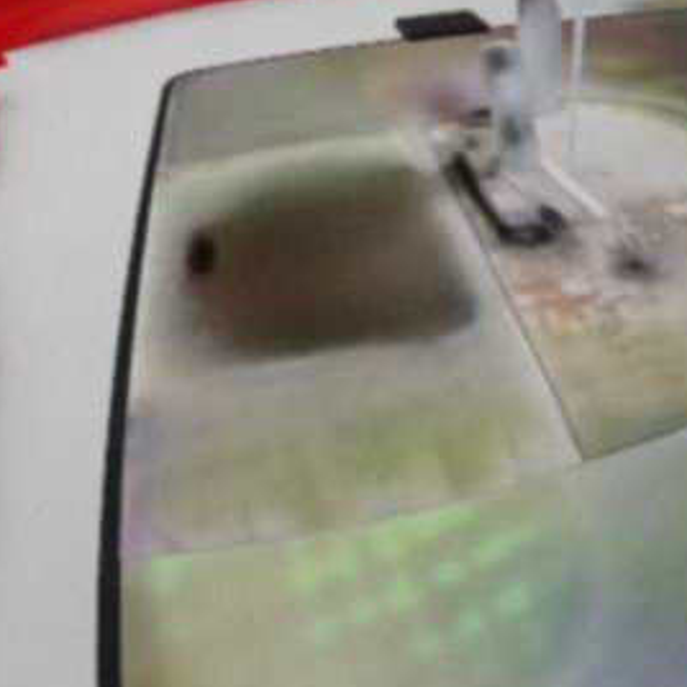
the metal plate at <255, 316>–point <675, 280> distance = 0.06 metres
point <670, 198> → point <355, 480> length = 0.07 metres
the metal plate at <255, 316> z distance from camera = 0.09 metres
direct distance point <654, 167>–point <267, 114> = 0.08 metres
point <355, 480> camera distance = 0.07 metres
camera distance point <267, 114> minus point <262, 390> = 0.06 metres
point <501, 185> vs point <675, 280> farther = point <501, 185>
